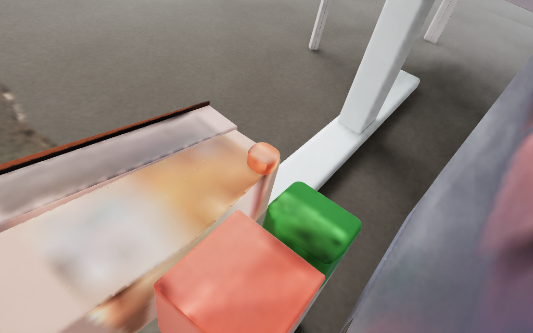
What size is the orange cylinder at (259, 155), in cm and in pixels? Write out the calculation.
Physical size ≈ 2.5 cm
Opposite edges: (249, 149), (276, 167)
Size in pixels = √((276 − 249)² + (167 − 149)²) = 32 px
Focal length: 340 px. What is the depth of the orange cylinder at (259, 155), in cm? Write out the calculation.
Depth = focal length × physical size / size in pixels = 340 × 2.5 / 32 = 26.6 cm
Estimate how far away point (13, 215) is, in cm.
20.2
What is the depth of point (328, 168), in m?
0.55
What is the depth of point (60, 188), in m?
0.22
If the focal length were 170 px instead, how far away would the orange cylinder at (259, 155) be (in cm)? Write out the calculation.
Depth = focal length × physical size / size in pixels = 170 × 2.5 / 32 = 13.3 cm
